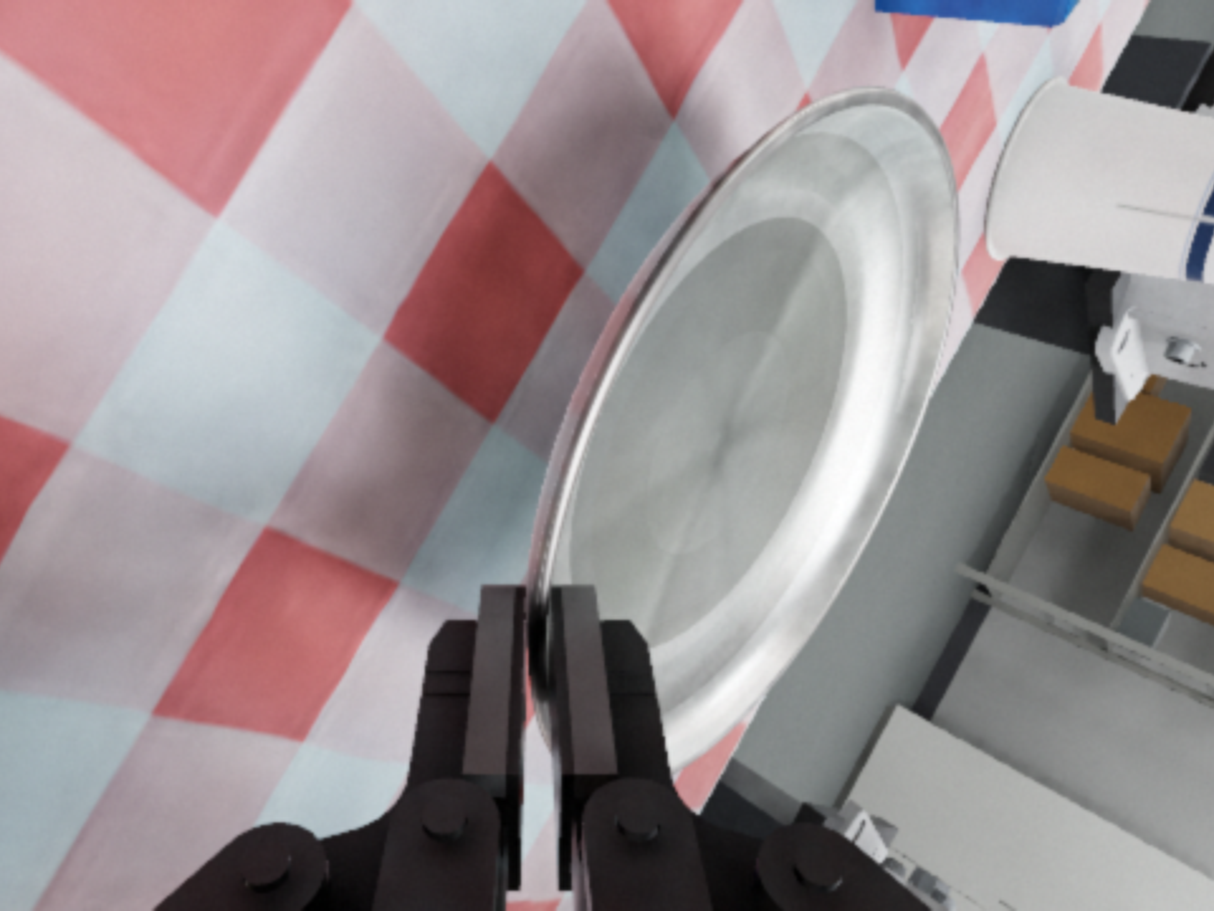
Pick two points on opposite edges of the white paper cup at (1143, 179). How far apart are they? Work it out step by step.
Real size ≈ 6.0 cm
Opposite edges: (1120, 270), (1162, 106)
Apparent size = √((1162 − 1120)² + (270 − 106)²) = 169 px
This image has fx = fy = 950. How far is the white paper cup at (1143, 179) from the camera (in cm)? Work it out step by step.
Distance = focal length × real size / apparent size = 950 × 6.0 / 169 = 33.7 cm
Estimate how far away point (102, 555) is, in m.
0.153
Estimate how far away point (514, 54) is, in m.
0.176
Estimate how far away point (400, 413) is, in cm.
18.8
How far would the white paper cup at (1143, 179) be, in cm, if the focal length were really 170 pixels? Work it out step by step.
Distance = focal length × real size / apparent size = 170 × 6.0 / 169 = 6.0 cm
